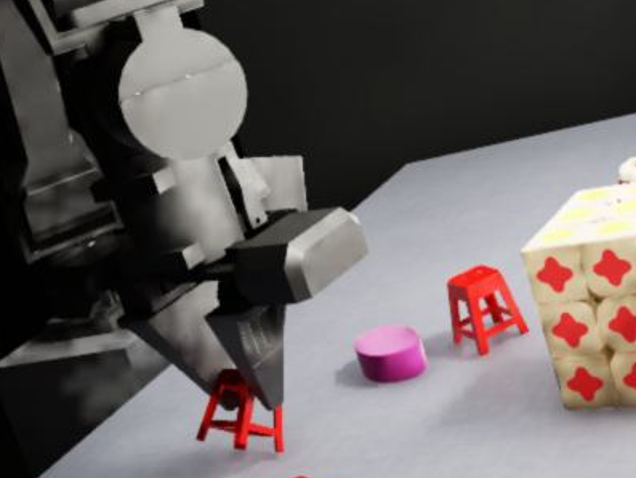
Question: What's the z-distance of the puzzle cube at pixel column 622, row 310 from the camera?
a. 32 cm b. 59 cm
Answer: b.

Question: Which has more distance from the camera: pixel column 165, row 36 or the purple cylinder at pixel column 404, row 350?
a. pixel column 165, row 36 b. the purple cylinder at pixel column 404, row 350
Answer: b.

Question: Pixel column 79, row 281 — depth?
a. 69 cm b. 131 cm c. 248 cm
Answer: a.

